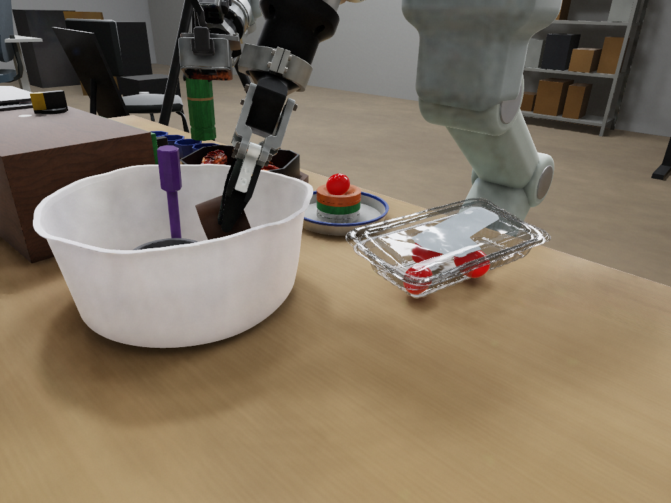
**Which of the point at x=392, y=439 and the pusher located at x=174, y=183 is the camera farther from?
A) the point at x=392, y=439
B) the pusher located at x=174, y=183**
B) the pusher located at x=174, y=183

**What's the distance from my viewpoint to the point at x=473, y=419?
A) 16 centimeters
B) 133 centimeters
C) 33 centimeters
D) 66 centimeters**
C) 33 centimeters

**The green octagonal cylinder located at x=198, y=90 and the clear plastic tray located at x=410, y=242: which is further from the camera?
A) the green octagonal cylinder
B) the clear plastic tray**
A) the green octagonal cylinder

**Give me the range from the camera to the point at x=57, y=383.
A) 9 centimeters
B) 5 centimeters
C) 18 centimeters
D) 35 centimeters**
D) 35 centimeters

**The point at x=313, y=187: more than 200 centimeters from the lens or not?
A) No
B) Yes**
A) No

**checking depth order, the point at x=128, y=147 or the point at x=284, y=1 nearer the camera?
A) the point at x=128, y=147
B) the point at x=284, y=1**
B) the point at x=284, y=1

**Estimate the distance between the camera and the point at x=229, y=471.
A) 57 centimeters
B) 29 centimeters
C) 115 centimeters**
B) 29 centimeters

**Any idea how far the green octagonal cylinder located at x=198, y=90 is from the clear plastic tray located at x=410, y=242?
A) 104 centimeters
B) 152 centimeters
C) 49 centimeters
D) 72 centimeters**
C) 49 centimeters

